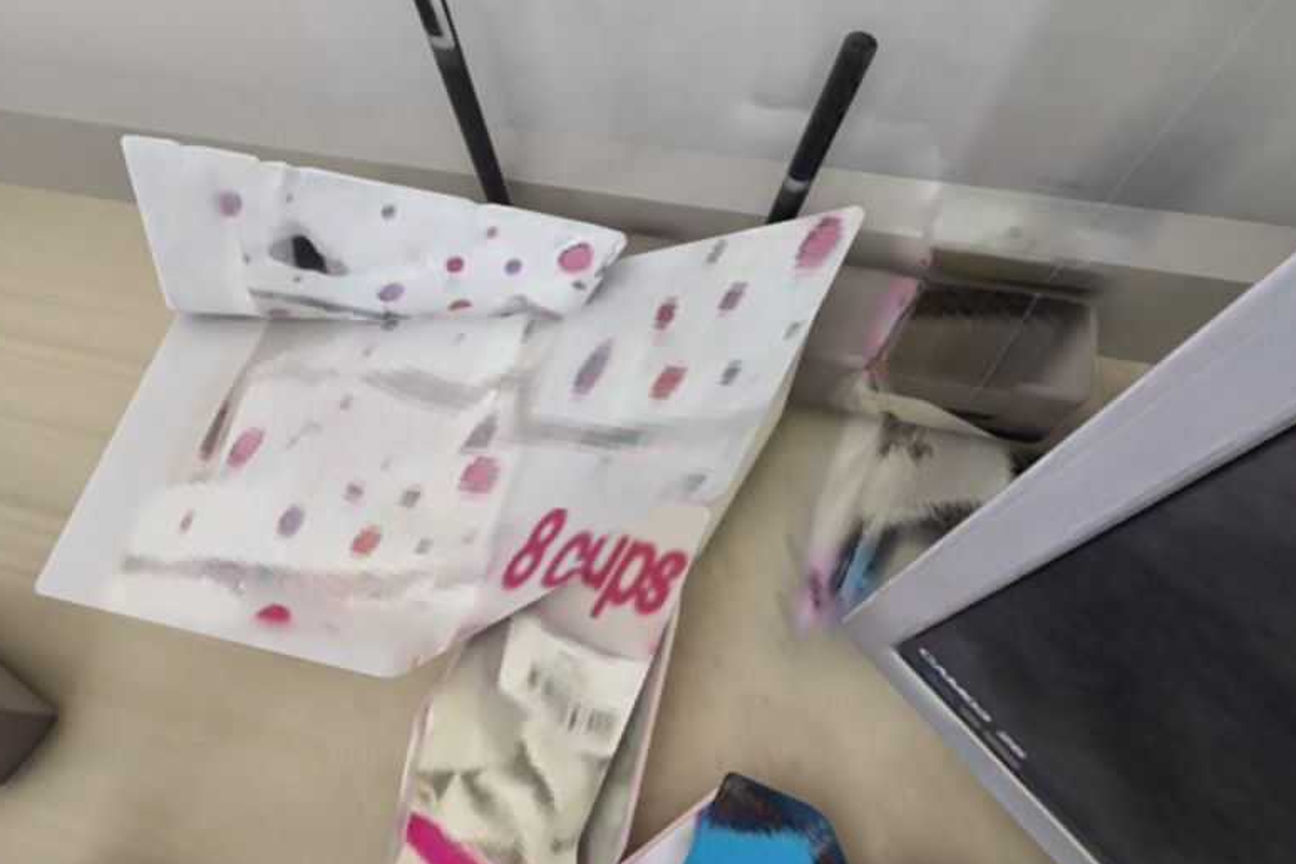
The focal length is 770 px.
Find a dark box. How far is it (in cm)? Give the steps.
Position in the image: (990, 372)
Opposite edges: (936, 426), (957, 281)
Span in the image = sqrt((957 - 936)^2 + (426 - 281)^2) = 147 px
Actual span: about 6.4 cm
Depth = focal length * actual span / span in the image = 770 * 6.4 / 147 = 33.5 cm
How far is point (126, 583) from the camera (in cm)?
24.7
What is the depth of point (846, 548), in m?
0.339
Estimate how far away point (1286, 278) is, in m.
0.087
